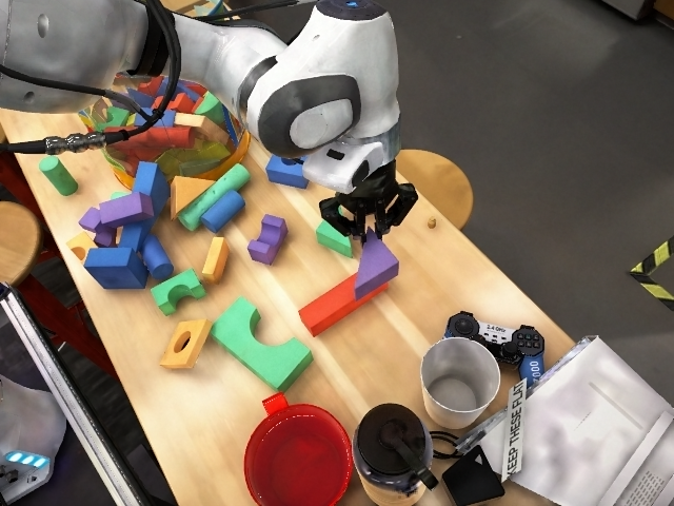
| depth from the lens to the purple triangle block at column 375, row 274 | 73.8 cm. |
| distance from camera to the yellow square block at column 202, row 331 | 81.6 cm. |
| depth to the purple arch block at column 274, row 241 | 93.6 cm. |
